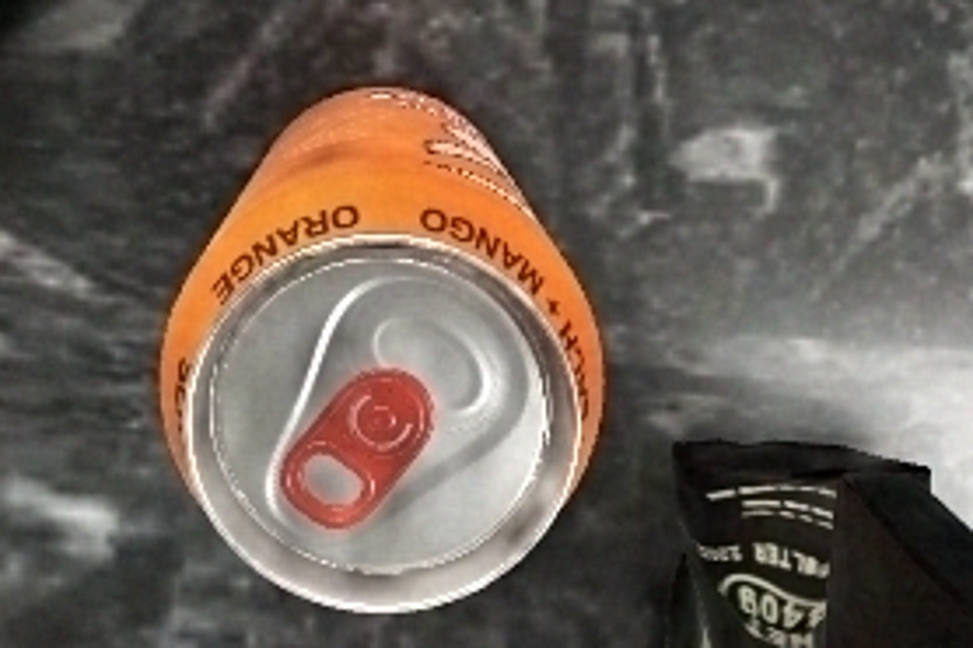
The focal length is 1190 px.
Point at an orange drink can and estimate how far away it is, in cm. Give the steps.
Pixel: (313, 422)
Endpoints: (249, 182), (507, 570)
Apparent span = √((507 − 249)² + (570 − 182)²) = 466 px
Actual span ≈ 7.0 cm
Depth = focal length × actual span ÷ apparent span = 1190 × 7.0 ÷ 466 = 17.9 cm
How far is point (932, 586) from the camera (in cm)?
9.7
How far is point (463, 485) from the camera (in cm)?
16.7
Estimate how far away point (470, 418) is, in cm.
16.6
